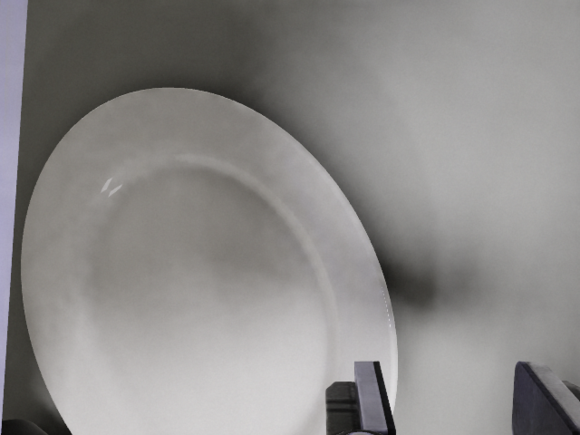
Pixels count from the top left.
### Calculate the distance from the surface at (x=138, y=362) to the surface at (x=320, y=178).
(A) 30.5 centimetres (B) 146.7 centimetres (C) 66.9 centimetres (D) 13.9 centimetres
(D)

### What's the distance from my viewpoint to the surface at (x=345, y=311)?
(A) 21.8 centimetres (B) 11.1 centimetres
(A)

### Tell me the distance from the viewpoint to the surface at (x=72, y=290).
(A) 14.8 centimetres (B) 29.4 centimetres (C) 7.4 centimetres (D) 58.5 centimetres
(B)

